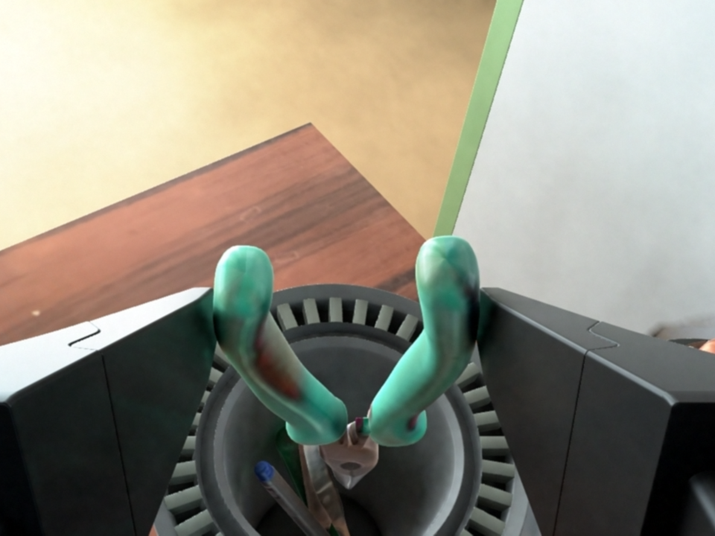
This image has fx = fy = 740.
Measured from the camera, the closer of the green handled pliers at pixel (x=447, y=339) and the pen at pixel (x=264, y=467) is the green handled pliers.
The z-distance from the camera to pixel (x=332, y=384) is 14.1 inches.
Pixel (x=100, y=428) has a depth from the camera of 3.8 inches.
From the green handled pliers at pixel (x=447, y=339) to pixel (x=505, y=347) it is 0.6 inches.
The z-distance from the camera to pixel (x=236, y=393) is 12.4 inches.
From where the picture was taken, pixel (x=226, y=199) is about 23.8 inches away.
